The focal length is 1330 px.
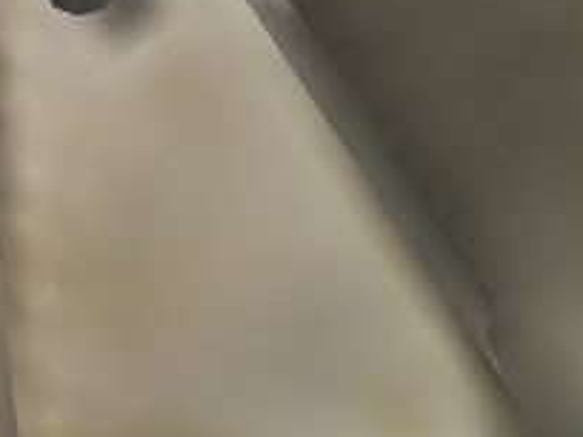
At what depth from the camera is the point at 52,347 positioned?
0.404 feet

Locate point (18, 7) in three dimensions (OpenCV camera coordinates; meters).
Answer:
(-0.025, -0.019, 0.121)

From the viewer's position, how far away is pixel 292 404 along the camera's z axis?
0.123m

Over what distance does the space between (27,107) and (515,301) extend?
9.2 cm

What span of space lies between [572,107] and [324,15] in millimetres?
37

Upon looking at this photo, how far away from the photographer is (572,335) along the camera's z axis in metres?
0.191

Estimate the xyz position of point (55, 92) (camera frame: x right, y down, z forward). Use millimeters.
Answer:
(-22, -12, 121)

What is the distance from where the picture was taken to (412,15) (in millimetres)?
188

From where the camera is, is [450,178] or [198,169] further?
[450,178]

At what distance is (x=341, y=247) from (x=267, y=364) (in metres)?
0.013

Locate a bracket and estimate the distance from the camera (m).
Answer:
(270, 327), 0.123 m

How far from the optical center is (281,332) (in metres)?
0.123

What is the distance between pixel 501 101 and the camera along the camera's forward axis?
0.189 meters

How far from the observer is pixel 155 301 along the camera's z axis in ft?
0.403

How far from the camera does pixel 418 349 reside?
0.123m
